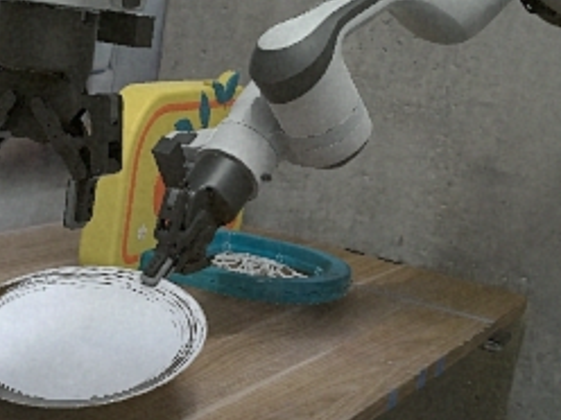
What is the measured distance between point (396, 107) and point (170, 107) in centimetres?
50.1

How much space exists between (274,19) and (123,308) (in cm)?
97.3

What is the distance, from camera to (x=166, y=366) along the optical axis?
3.368ft

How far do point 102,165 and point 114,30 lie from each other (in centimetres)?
12.4

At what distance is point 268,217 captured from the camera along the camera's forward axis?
201.5 cm

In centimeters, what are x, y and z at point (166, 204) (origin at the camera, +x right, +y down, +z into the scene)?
(-12.6, -0.6, 116.2)

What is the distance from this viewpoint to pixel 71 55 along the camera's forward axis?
0.759 metres

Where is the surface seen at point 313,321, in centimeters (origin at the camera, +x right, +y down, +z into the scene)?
(4.3, 15.2, 146.3)

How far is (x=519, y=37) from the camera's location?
1.775 m

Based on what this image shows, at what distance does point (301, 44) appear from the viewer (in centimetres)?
115.6

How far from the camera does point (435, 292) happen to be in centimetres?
173.2

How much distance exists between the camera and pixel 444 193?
6.086 feet

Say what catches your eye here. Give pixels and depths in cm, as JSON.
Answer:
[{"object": "round plate", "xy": [98, 333], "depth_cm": 108.2}]

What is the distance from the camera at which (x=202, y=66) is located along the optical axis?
6.733ft

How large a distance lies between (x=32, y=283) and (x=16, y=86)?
1.350 feet
